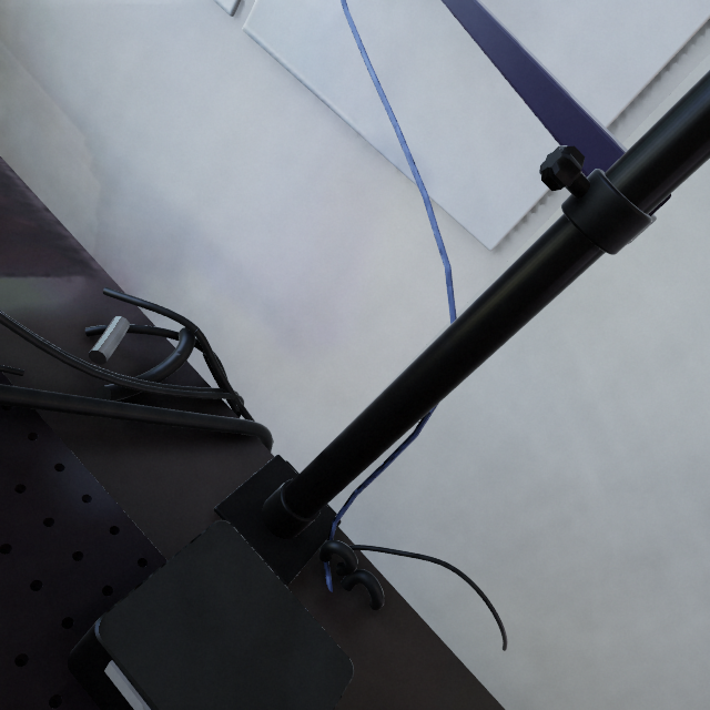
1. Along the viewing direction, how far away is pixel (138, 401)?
42.8 cm.
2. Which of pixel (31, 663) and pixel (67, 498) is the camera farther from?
Pixel (67, 498).
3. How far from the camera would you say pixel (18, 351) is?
39.7 cm.
